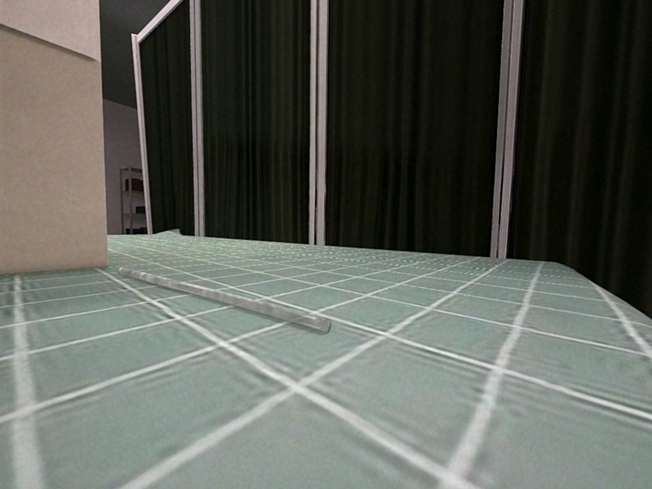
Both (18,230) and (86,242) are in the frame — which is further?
(86,242)

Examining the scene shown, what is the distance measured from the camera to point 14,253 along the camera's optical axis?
21.0 cm

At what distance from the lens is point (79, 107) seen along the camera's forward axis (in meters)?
0.232

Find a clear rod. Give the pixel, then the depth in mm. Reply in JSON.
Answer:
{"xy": [270, 312], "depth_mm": 121}

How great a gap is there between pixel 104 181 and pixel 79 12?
14.2 centimetres

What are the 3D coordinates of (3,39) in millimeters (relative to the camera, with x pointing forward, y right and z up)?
(199, -243, 154)

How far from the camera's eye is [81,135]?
23.5cm

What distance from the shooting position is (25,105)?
0.209 m

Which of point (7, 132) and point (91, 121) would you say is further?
point (91, 121)

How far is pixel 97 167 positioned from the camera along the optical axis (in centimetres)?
24.3

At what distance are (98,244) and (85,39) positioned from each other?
0.588 feet

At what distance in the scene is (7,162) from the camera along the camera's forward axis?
20.4cm

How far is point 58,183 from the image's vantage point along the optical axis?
225 mm

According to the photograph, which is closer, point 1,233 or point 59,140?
point 1,233

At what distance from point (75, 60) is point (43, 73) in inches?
1.07

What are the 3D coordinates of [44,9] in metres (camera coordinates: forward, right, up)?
(0.212, -0.226, 0.189)

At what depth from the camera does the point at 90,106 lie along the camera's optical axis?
23.7 centimetres
